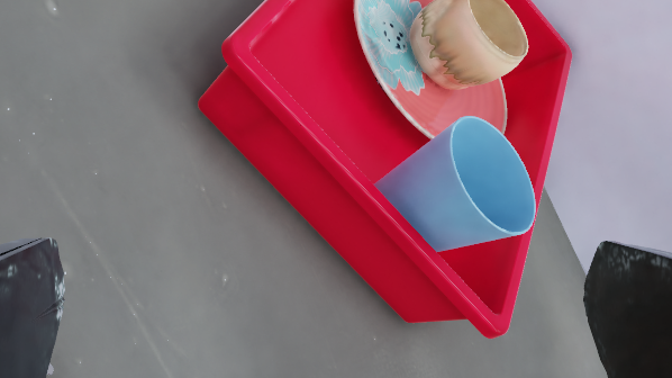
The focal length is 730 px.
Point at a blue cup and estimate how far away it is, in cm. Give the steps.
Pixel: (492, 199)
Edge pixels: (427, 144), (499, 238)
Apparent span = √((499 - 427)² + (238 - 144)²) = 118 px
Actual span ≈ 8.1 cm
Depth = focal length × actual span / apparent span = 730 × 8.1 / 118 = 50.1 cm
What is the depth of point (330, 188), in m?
0.53
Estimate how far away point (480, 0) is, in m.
0.74
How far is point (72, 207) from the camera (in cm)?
45.2
